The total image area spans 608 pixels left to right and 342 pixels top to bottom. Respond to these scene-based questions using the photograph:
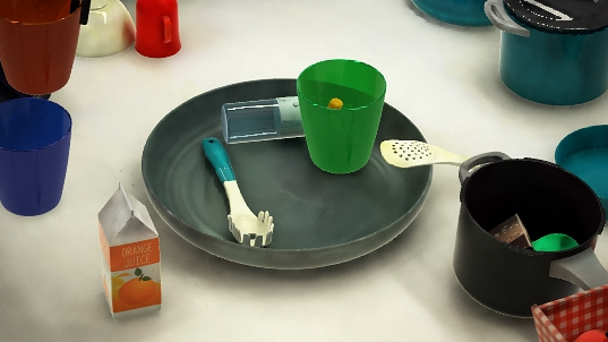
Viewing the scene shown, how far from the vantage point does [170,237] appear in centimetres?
167.7

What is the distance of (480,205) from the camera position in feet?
5.378

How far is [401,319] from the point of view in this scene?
5.240ft

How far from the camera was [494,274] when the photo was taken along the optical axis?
1.567m

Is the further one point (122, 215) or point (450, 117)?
point (450, 117)

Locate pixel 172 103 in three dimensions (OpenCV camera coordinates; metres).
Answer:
(-0.121, -0.062, 1.837)

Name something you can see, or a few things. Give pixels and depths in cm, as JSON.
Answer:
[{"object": "pasta server", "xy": [238, 220], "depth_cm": 167.8}, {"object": "green cup", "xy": [357, 87], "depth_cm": 175.3}, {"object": "blue cup", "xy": [16, 151], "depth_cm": 163.7}]

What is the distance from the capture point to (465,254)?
5.196 feet

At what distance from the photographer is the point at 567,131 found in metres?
1.813

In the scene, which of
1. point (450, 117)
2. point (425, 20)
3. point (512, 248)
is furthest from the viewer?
point (425, 20)

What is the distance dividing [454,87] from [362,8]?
16.1 centimetres

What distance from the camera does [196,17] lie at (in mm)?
1958

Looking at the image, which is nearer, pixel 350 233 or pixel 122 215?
pixel 122 215

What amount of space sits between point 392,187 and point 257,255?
173 mm

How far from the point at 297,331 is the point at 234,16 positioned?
0.474m

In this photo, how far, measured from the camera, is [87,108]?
1828 millimetres

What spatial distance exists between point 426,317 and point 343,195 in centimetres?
16.5

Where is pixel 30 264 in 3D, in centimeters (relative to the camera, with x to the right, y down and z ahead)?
(-22.7, 7.7, 164.4)
